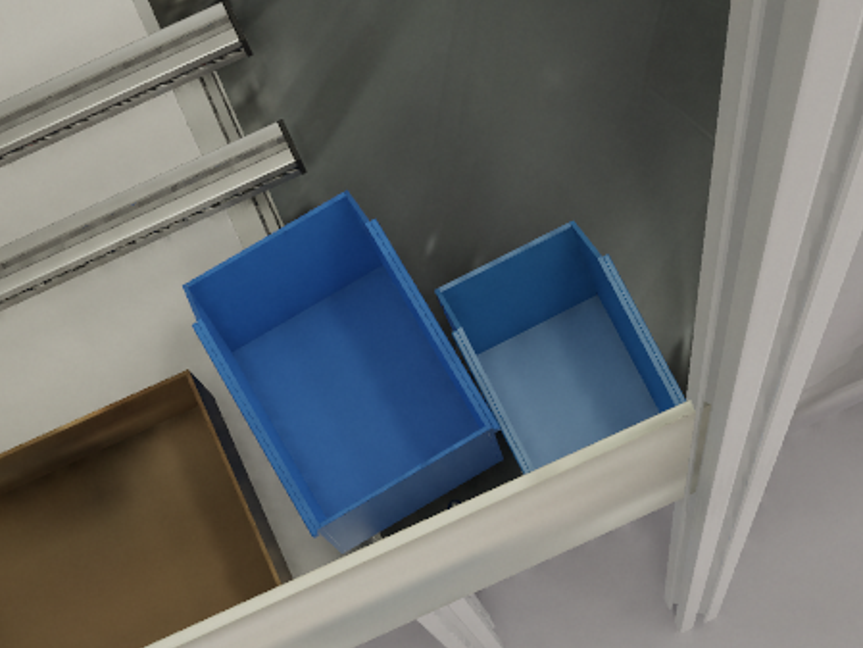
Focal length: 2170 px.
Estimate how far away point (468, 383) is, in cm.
126.5
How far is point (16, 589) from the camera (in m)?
1.37
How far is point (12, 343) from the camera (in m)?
1.40
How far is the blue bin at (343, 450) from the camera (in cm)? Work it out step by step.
Real size ~ 19.3 cm
Edges: (264, 238), (420, 507)
Apparent size = sqrt((420 - 264)**2 + (507 - 238)**2) = 311 px
Depth = focal length * real size / apparent size = 2170 * 19.3 / 311 = 134.7 cm
